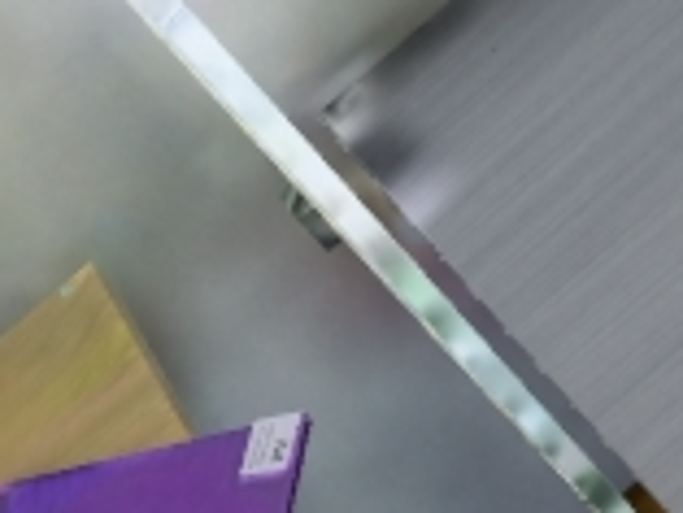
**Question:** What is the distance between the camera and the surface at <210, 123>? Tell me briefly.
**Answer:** Depth: 5.5ft.

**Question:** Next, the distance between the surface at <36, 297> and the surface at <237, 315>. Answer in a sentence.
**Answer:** I get 0.6ft.

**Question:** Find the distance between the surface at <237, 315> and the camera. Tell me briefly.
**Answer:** Estimated at 5.9ft.

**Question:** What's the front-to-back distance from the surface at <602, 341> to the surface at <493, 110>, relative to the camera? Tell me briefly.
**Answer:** Just about 0.7ft.

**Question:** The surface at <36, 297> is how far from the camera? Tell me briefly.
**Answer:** About 5.6ft from the camera.

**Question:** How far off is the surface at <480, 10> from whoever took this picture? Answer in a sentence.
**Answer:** I'd say 5.3ft.

